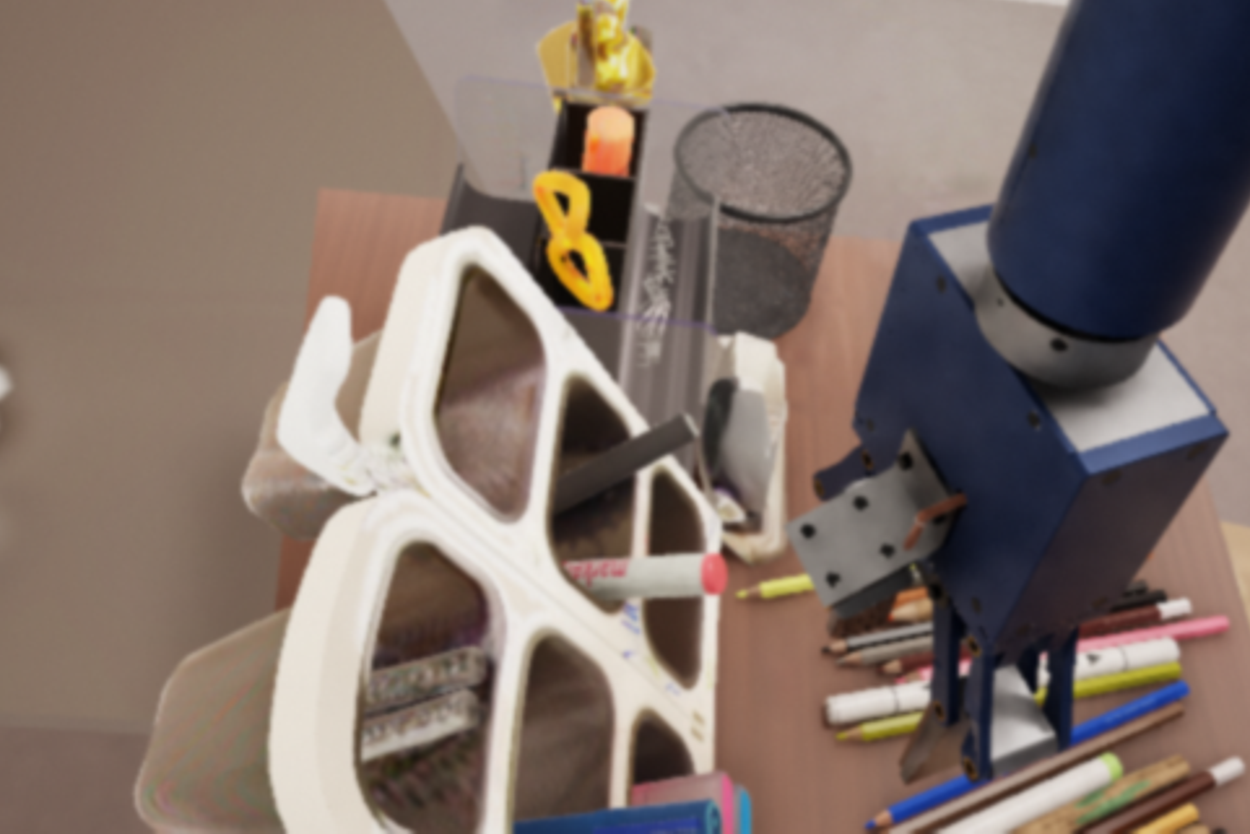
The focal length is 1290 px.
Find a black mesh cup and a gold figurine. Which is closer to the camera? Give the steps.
Black mesh cup: at (760, 318), depth ≈ 67.1 cm
Gold figurine: at (596, 35), depth ≈ 57.2 cm
Comparison: 57.2 < 67.1
Closer to the camera: gold figurine
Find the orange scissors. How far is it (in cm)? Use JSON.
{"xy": [567, 227], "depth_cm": 47.8}
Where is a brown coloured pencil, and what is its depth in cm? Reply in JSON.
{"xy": [1056, 762], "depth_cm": 54.4}
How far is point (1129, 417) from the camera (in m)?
0.284
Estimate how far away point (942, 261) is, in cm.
30.8
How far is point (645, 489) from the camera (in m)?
0.500
